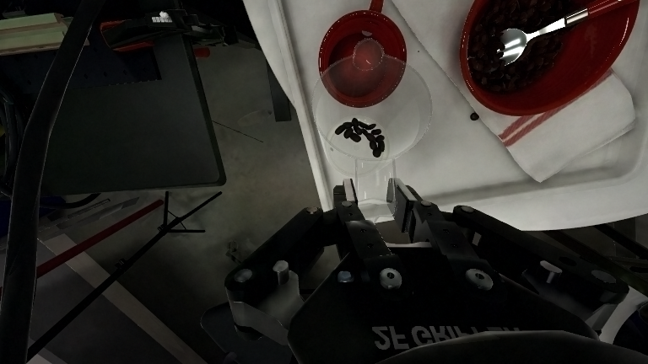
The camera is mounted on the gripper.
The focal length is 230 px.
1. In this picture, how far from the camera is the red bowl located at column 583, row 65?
258 millimetres
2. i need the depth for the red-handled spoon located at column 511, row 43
274 millimetres
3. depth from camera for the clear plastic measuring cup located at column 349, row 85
193 millimetres
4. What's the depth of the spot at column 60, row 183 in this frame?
341 millimetres
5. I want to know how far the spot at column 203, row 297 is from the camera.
1577 millimetres
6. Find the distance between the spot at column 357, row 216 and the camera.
112 millimetres
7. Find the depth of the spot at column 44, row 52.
266 millimetres
